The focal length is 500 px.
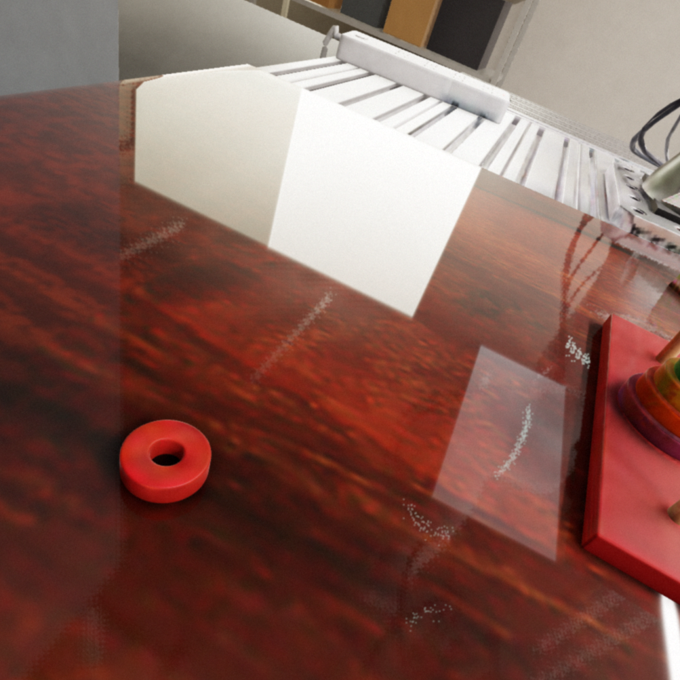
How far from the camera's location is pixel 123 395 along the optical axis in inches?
6.55

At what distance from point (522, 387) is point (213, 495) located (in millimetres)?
154

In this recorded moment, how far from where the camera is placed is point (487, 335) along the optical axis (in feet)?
0.86

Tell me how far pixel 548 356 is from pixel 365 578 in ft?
0.56

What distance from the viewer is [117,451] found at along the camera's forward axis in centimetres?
15.0

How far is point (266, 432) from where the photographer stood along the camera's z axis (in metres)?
0.17

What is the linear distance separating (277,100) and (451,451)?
398 mm

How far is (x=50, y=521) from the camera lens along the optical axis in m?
0.13

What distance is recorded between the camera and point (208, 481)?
0.15 m

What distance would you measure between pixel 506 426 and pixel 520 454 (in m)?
0.01

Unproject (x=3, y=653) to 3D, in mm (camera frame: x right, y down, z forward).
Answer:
(-72, 67, 105)

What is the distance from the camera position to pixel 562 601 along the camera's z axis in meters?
0.15

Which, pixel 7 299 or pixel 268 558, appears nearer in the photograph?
pixel 268 558

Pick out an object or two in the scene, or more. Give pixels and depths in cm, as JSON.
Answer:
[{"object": "white power strip", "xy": [466, 88], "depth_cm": 67.3}, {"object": "purple large hanoi block", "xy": [676, 449], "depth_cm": 20.4}, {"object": "red small ring", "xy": [140, 482], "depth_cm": 13.5}]

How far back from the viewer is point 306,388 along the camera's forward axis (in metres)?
0.19

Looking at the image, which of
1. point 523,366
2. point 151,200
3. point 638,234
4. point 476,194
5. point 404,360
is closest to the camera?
point 404,360

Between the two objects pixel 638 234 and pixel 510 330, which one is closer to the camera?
pixel 510 330

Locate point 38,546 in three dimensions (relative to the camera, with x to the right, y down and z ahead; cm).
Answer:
(-7.5, 5.2, 12.3)
